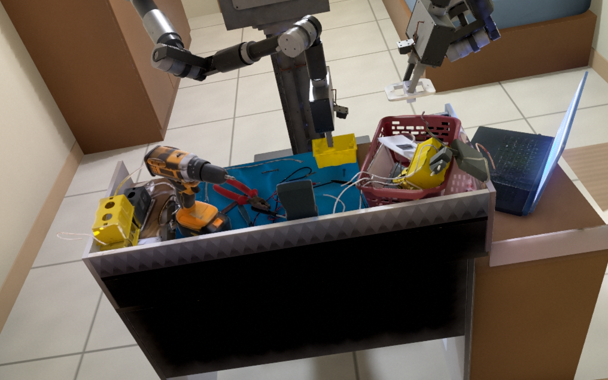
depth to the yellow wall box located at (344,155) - 1.28 metres
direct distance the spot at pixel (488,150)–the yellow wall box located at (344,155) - 0.47 metres
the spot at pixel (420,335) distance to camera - 1.35 metres
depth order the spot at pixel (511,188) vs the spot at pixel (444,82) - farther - the spot at pixel (444,82)
